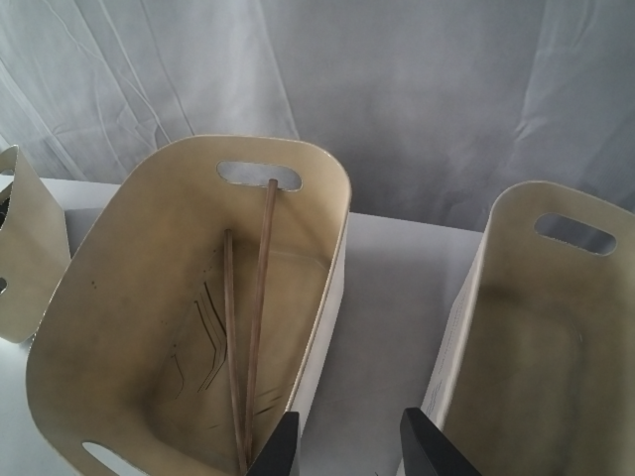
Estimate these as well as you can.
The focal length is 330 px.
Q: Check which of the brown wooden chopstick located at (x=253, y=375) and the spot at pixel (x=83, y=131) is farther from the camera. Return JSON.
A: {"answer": "spot at pixel (x=83, y=131)"}
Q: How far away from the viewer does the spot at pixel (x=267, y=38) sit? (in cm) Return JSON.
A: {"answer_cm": 26.8}
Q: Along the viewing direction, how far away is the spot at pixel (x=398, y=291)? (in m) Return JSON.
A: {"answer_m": 0.311}
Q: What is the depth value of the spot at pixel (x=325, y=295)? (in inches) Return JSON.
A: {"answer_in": 6.2}
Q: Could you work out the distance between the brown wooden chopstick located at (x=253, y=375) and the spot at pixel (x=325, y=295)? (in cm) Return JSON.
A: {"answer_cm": 12.6}
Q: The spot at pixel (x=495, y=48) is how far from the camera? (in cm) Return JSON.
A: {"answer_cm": 22.4}
